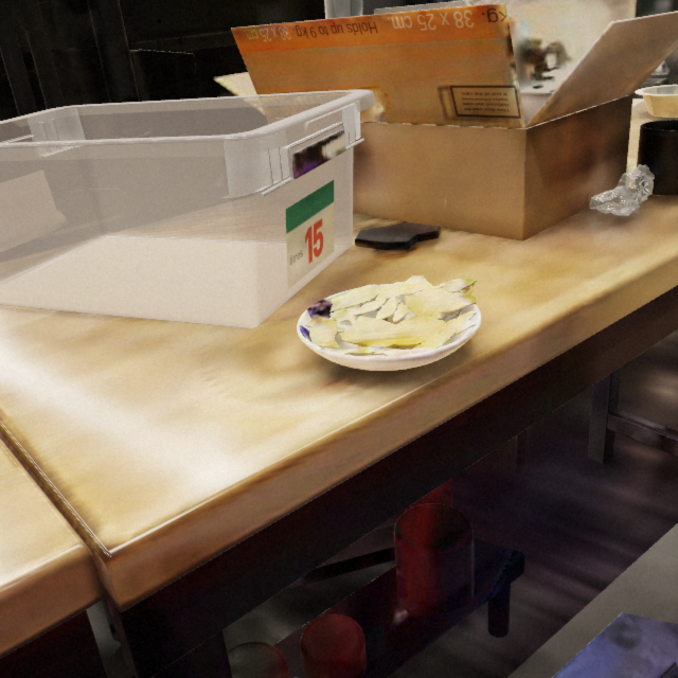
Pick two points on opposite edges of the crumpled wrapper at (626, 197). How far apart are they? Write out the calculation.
Actual size ≈ 3.9 cm
Edge pixels: (617, 185), (637, 212)
Apparent size = √((637 - 617)² + (212 - 185)²) = 34 px
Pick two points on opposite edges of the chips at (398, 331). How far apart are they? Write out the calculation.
Actual size ≈ 7.0 cm
Edge pixels: (344, 331), (441, 331)
Apparent size = 441 - 344 = 97 px
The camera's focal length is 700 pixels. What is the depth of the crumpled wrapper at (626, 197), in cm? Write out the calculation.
Distance = focal length · actual size / apparent size = 700 · 3.9 / 34 = 80.3 cm
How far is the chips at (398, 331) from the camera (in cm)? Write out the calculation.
Distance = focal length · actual size / apparent size = 700 · 7.0 / 97 = 50.5 cm
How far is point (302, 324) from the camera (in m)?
0.53
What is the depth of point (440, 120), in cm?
75.2
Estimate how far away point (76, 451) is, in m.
0.44
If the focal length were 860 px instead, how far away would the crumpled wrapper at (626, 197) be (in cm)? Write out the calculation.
Distance = focal length · actual size / apparent size = 860 · 3.9 / 34 = 98.6 cm
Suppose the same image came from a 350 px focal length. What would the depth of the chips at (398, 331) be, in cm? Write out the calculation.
Distance = focal length · actual size / apparent size = 350 · 7.0 / 97 = 25.3 cm
